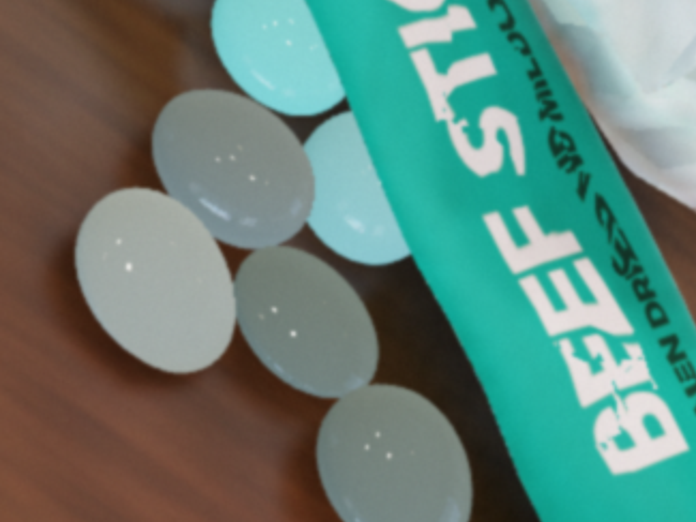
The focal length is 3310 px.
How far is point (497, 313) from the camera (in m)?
0.362
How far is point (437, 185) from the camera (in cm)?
36.5
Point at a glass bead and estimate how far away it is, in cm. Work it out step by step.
Pixel: (150, 251)
Edges: (102, 199), (211, 363)
Apparent size = √((211 - 102)² + (363 - 199)²) = 197 px
True size ≈ 2.1 cm
Distance = focal length · true size / apparent size = 3310 · 2.1 / 197 = 35.3 cm
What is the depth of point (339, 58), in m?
0.369
